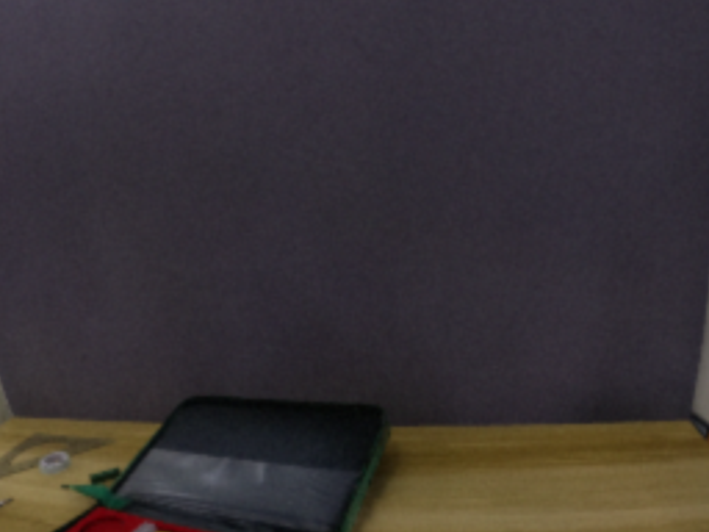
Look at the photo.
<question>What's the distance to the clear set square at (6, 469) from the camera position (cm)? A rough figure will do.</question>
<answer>Approximately 58 cm.</answer>
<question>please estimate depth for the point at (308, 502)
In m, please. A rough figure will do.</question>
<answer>Approximately 0.45 m.</answer>
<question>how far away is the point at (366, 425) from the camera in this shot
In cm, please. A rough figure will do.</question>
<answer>Approximately 55 cm.</answer>
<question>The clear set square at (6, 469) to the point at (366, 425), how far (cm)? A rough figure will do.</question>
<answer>Approximately 49 cm.</answer>
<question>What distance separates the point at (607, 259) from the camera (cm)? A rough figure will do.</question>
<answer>Approximately 55 cm.</answer>
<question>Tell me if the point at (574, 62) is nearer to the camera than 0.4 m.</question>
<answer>No.</answer>
